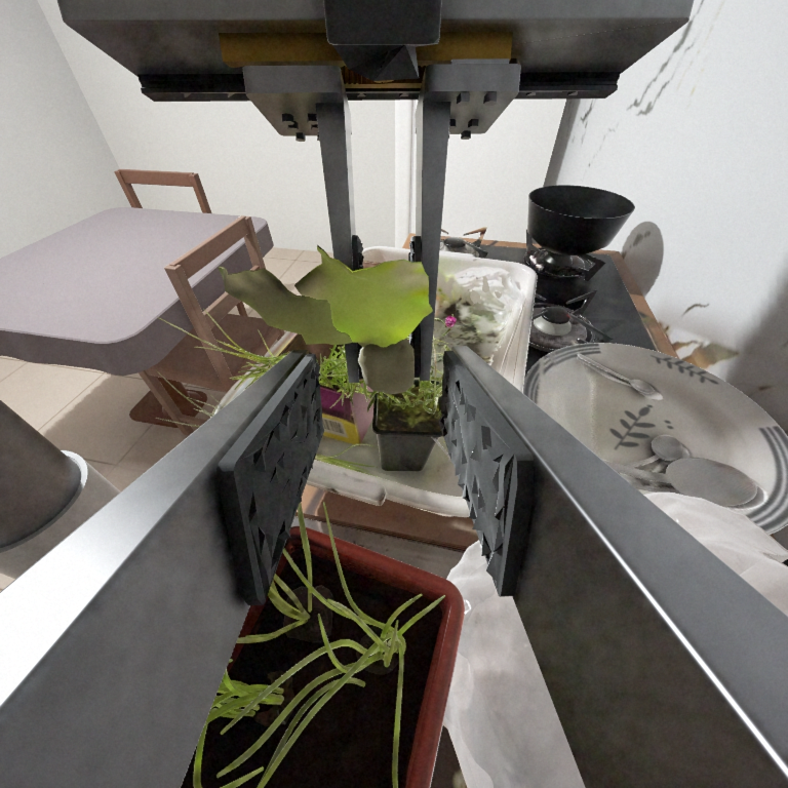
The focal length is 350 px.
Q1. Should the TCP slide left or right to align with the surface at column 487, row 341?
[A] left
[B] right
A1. B

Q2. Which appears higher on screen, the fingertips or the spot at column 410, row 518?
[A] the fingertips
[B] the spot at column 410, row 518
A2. A

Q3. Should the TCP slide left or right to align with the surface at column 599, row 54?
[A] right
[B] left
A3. A

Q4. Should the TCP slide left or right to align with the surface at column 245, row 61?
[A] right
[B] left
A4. B

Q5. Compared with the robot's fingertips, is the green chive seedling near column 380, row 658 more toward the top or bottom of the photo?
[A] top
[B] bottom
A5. B

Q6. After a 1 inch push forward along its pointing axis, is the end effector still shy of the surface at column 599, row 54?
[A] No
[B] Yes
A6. B

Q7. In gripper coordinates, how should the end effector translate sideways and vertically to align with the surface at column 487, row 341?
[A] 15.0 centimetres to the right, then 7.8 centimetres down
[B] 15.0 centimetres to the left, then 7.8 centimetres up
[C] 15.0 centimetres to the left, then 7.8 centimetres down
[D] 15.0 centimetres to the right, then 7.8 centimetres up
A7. A

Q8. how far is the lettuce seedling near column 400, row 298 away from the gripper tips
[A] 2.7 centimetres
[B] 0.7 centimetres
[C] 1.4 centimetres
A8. A

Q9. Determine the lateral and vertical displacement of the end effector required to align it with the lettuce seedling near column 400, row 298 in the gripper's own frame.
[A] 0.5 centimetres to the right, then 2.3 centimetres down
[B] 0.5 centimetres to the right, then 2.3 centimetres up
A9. B

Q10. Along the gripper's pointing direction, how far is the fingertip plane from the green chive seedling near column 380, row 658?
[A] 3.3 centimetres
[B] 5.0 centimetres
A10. B

